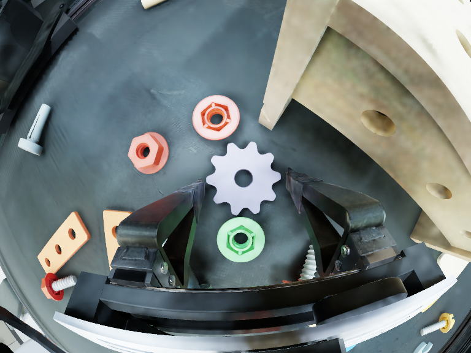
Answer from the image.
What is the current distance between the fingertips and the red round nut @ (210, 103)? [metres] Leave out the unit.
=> 0.061
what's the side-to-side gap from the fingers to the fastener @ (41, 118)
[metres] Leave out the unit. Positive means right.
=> -0.222
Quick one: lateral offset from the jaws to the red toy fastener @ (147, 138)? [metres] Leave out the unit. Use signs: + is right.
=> -0.074
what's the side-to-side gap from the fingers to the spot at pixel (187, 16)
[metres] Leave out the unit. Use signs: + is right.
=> -0.054
